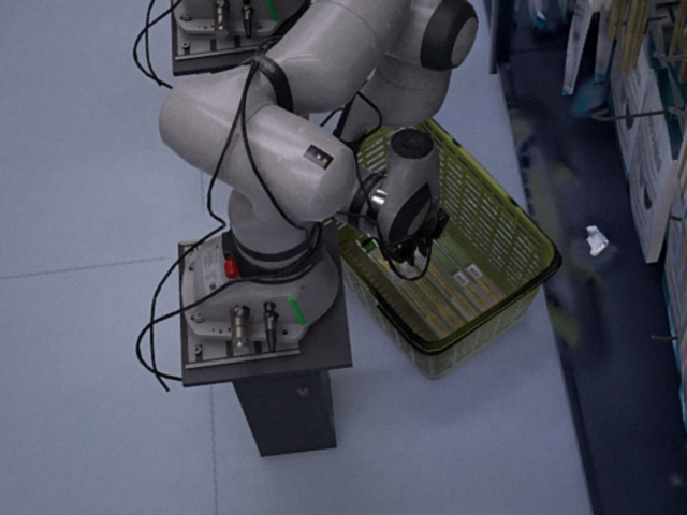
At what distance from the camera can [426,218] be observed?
1.88m

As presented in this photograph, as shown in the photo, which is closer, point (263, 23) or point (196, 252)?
point (196, 252)

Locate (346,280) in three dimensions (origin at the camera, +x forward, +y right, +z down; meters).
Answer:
(2.118, 0.005, 0.042)

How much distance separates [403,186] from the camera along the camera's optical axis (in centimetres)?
181.9

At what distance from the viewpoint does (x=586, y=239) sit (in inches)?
80.66

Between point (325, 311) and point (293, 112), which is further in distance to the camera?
point (325, 311)

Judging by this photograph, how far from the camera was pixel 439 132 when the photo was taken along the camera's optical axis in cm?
205.0

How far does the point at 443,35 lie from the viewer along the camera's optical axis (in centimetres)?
148.8

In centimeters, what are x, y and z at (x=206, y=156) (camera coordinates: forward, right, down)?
(134.3, -15.8, -11.7)

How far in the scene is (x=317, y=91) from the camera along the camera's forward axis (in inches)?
54.60

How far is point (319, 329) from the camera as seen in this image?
1.64 metres

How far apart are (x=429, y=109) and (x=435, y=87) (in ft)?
0.13

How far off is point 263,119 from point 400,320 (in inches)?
24.64

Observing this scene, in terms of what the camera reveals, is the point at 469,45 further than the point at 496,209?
No

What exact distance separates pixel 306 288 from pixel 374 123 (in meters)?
0.31

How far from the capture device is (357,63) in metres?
1.39

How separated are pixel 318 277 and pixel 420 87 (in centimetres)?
31.4
